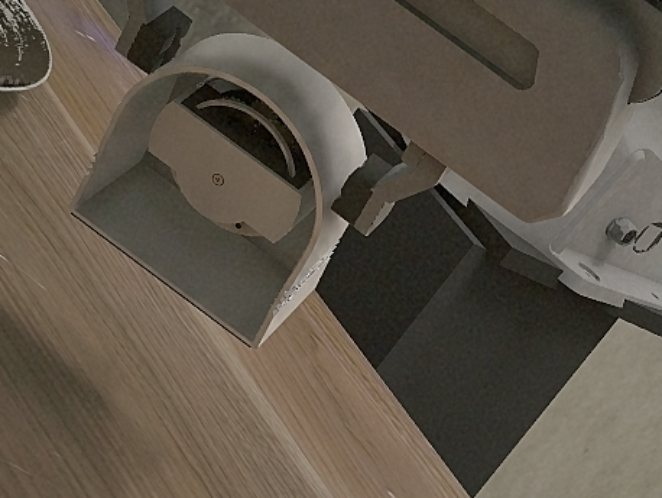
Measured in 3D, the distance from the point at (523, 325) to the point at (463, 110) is seventy-two centimetres.
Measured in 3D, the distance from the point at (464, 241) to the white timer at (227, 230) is fifty-five centimetres.
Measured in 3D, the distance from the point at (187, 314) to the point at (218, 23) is ninety-nine centimetres.
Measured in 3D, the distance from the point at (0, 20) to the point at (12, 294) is twenty-six centimetres.
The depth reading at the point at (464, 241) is one hundred forty-two centimetres.
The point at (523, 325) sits one hundred forty-eight centimetres from the camera.
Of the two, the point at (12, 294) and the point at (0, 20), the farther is the point at (0, 20).
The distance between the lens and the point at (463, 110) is seventy-six centimetres.
